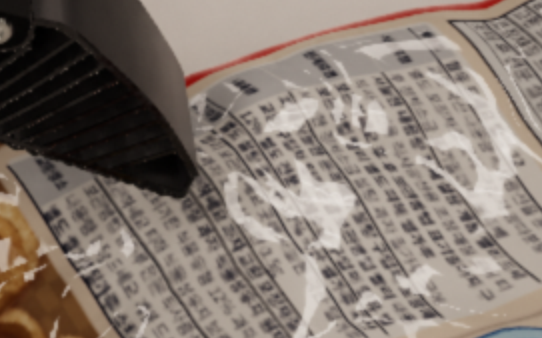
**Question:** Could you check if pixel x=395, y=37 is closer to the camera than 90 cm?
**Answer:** Yes.

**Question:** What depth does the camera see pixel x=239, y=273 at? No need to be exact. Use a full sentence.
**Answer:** From the viewpoint of this photo, pixel x=239, y=273 is 56 cm away.

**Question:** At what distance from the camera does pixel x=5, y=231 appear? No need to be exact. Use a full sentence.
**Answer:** From where the picture was taken, pixel x=5, y=231 is about 57 cm away.

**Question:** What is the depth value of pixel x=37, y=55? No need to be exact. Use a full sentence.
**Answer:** The camera sees pixel x=37, y=55 at a depth of 52 cm.

